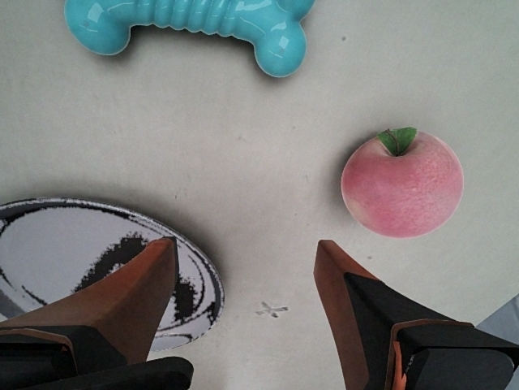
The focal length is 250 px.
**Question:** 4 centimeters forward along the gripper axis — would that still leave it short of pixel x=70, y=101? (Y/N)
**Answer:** Y

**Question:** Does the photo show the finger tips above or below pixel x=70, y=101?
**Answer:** below

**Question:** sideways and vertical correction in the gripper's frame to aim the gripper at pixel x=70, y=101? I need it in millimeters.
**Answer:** left by 126 millimeters; up by 68 millimeters

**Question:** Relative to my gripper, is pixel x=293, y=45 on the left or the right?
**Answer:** right

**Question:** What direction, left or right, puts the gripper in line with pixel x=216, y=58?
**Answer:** left

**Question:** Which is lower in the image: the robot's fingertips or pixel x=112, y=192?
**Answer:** the robot's fingertips

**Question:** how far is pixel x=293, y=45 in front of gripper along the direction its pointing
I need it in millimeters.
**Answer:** roughly 54 millimeters

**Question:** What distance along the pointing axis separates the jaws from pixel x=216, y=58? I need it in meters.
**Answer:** roughly 0.084 meters

